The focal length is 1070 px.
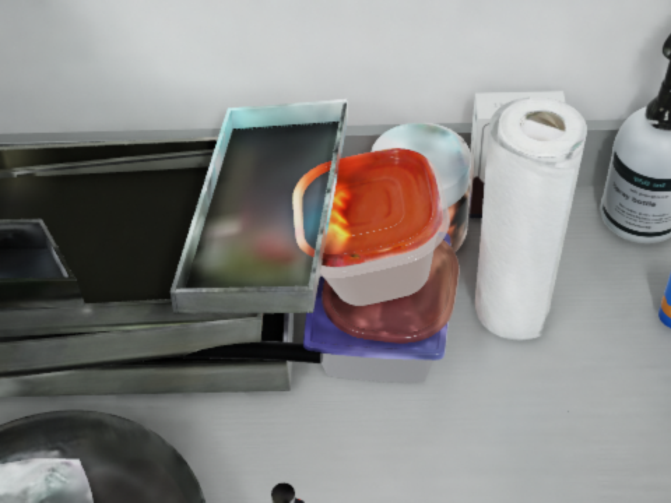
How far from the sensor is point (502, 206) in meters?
1.06

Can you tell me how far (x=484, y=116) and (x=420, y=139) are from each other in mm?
82

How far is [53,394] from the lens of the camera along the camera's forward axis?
1.18 m

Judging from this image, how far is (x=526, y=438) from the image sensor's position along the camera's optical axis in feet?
3.68

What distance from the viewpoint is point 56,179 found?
128.1 cm

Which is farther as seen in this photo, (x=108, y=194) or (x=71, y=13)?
(x=108, y=194)

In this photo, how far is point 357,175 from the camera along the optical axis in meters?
1.12

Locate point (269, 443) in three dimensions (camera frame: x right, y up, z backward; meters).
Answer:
(-0.070, -0.203, -1.130)

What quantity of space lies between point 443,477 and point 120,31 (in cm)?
60.3

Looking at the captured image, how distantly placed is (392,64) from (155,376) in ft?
1.45

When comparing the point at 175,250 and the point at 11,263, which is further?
the point at 175,250

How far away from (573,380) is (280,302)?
0.37 metres

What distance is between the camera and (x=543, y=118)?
104.9 centimetres

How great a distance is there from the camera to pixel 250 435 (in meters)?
1.14

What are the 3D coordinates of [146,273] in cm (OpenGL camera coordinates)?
(-21.0, -2.4, -118.6)

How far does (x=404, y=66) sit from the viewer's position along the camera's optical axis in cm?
123.3

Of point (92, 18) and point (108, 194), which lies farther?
point (108, 194)
